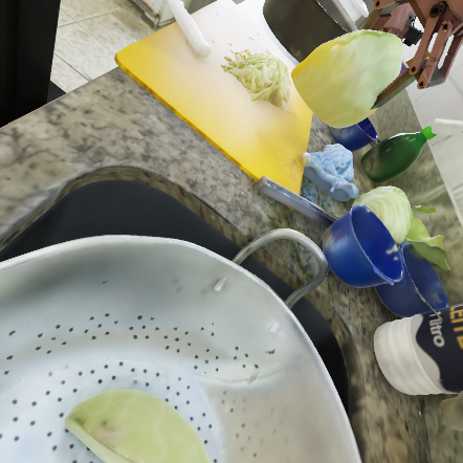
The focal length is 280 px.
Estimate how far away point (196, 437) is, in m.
0.241
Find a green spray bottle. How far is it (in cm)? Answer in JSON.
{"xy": [393, 158], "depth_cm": 58.6}
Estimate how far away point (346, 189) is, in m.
0.462
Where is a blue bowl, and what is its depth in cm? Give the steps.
Position in the image: (365, 258)
Endpoints: (339, 219), (382, 283)
Size in pixels = √((382 - 339)² + (283 - 219)²) = 77 px
Actual size ≈ 9.7 cm
Depth = focal length × actual size / size in pixels = 280 × 9.7 / 77 = 35.3 cm
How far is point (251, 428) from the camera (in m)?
0.328
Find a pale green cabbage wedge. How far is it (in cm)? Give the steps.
Position in the image: (360, 68)
Endpoints: (325, 42), (377, 98)
Size in pixels = √((377 - 325)² + (98 - 42)²) = 76 px
Actual size ≈ 9.2 cm
Depth = focal length × actual size / size in pixels = 280 × 9.2 / 76 = 33.9 cm
